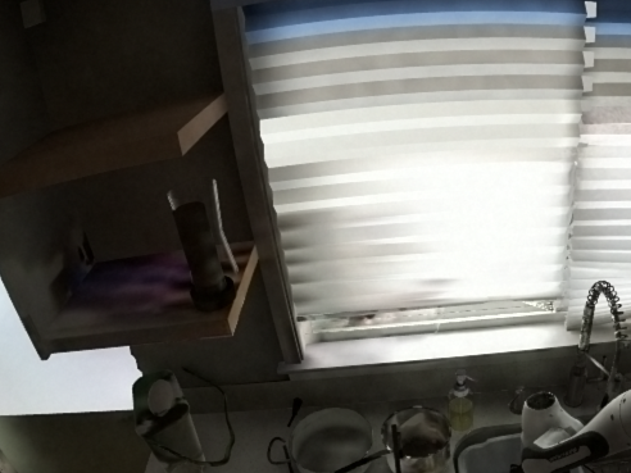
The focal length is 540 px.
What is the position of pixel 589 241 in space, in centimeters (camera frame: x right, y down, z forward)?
(65.6, -0.3, 118.6)

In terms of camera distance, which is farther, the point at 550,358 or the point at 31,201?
the point at 550,358

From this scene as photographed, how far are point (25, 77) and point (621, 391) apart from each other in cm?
169.8

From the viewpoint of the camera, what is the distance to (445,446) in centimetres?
114.4

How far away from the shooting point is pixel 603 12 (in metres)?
0.966

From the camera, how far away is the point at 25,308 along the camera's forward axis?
1.012 metres

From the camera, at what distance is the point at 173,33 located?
1.061 metres

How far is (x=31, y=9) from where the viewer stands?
3.370 feet

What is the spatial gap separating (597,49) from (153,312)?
106.3cm

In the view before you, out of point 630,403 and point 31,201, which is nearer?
point 630,403

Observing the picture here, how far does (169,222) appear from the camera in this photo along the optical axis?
125.9 cm

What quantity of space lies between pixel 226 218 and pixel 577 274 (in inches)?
34.01

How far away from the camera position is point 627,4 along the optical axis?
3.091ft

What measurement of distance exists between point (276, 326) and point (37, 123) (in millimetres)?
766

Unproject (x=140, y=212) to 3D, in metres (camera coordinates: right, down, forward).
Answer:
(-0.419, -0.068, 1.252)

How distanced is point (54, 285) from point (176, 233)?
0.312 m

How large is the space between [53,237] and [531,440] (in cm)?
119.5

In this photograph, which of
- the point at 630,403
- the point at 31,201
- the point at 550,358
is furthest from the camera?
the point at 550,358

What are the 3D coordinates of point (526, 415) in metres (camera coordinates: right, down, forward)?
(0.466, 0.398, 1.087)

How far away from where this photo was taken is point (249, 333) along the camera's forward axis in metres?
1.388

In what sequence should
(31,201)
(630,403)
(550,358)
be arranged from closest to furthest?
(630,403)
(31,201)
(550,358)

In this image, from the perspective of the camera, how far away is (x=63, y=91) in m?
1.129
